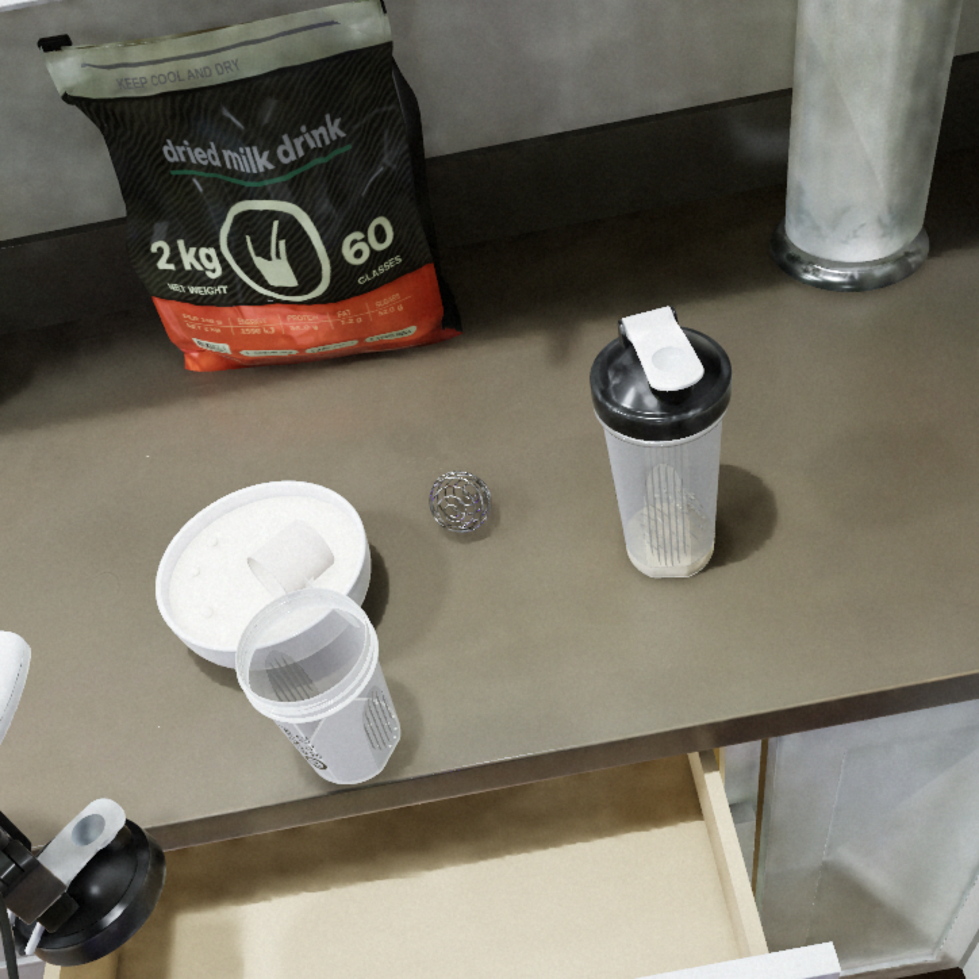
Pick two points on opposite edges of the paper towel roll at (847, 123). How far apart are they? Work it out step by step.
Real size: about 13.2 cm
Edge pixels: (791, 120), (939, 129)
Apparent size = sqrt((939 - 791)^2 + (129 - 120)^2) = 148 px
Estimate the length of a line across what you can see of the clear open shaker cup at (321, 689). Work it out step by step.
Real size: about 8.5 cm
Edge pixels: (281, 728), (377, 636)
Apparent size = sqrt((377 - 281)^2 + (728 - 636)^2) = 133 px
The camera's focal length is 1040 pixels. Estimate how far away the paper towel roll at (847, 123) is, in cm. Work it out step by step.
Depth = focal length * real size / apparent size = 1040 * 13.2 / 148 = 92.8 cm
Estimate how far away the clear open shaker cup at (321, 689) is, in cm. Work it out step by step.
Depth = focal length * real size / apparent size = 1040 * 8.5 / 133 = 66.5 cm
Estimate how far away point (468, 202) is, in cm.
111.6
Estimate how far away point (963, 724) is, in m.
0.824
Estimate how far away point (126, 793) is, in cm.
77.0
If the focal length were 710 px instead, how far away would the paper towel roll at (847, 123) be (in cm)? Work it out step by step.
Depth = focal length * real size / apparent size = 710 * 13.2 / 148 = 63.3 cm
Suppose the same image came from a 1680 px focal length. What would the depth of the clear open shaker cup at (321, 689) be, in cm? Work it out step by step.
Depth = focal length * real size / apparent size = 1680 * 8.5 / 133 = 107.4 cm
